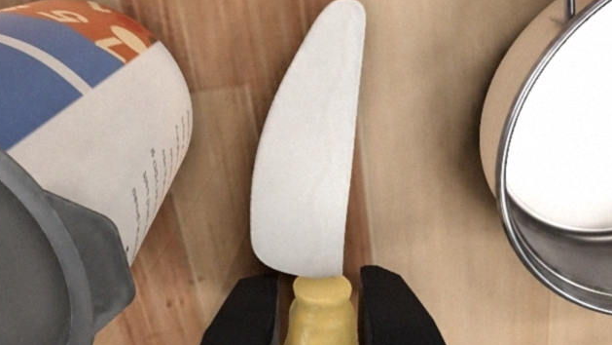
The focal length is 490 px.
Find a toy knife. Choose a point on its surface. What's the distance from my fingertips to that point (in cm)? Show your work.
Where the fingertips would meet: at (318, 300), depth ≈ 15.3 cm
Toy knife: at (285, 228), depth ≈ 13.1 cm
Forward = object depth − fingertip depth = 13.1 − 15.3 = -2.2 cm
Right of the fingertips ≈ -1.0 cm
Down from the fingertips ≈ -2.7 cm
Distance = √(forward² + right² + down²) = √((-2.2)² + (-1.0)² + (-2.7)²) = 3.6 cm
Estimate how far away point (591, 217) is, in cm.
15.4
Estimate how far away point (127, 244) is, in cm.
8.5
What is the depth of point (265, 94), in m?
0.140
